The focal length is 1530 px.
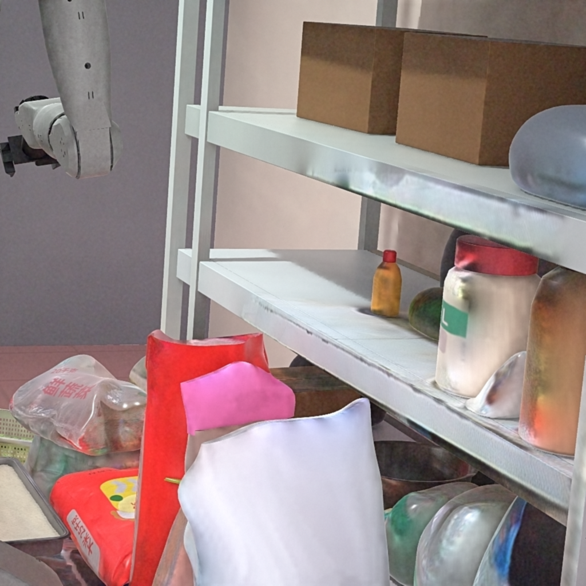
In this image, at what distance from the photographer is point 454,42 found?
3.072 m

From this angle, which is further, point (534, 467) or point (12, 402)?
point (12, 402)

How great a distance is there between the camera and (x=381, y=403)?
9.630ft

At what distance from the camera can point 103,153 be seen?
267.6cm

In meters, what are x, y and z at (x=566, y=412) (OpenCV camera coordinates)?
(0.431, 0.189, 2.405)

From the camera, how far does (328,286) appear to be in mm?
3735

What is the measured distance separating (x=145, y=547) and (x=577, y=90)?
4.124 feet

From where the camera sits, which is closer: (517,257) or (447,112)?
(517,257)

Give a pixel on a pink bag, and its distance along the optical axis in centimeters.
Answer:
(236, 398), 284.4 centimeters

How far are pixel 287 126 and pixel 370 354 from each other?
0.765 metres

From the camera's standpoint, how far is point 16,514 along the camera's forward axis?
11.784 ft

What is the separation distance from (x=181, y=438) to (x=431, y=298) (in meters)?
0.628

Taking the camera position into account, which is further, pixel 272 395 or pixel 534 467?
pixel 272 395

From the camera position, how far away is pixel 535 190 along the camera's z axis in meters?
2.522

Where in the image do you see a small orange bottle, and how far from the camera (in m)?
(387, 274), 3.400 m

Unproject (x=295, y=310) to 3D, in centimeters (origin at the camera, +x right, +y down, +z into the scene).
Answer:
(0.6, 3.9, 341.4)

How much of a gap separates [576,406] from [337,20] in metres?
2.721

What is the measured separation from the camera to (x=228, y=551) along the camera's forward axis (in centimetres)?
251.5

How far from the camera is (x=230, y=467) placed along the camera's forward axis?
248.3 cm
